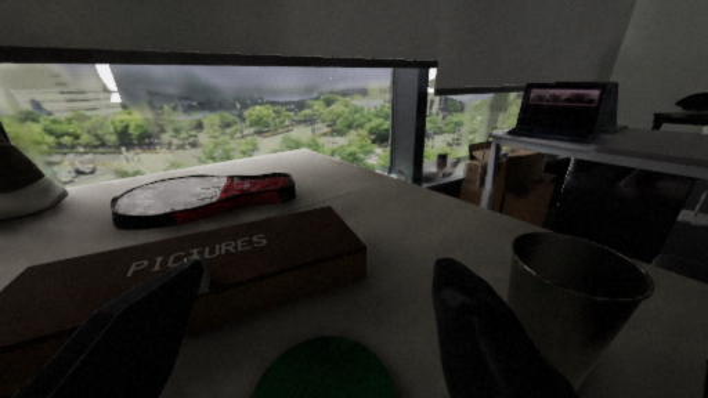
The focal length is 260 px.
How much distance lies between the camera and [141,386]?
63 millimetres

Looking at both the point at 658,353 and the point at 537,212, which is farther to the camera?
the point at 537,212

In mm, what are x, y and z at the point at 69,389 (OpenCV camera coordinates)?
(-51, 34, 47)

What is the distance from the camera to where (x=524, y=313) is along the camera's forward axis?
14.9 centimetres

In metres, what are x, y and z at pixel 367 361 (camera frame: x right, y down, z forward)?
(0.009, 0.108, 0.175)

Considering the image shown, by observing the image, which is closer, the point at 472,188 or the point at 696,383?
the point at 696,383

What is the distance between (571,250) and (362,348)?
15.1cm

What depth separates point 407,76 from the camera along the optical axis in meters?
1.241

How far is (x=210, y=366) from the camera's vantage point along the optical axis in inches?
7.07

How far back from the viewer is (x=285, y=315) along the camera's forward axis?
0.717 ft

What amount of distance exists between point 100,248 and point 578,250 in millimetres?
475

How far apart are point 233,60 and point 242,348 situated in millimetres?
803

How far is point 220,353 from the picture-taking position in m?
0.189

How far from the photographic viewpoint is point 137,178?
56.8cm

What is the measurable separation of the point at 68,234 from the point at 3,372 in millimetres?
263

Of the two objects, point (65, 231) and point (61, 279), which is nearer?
point (61, 279)

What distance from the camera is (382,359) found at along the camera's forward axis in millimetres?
181
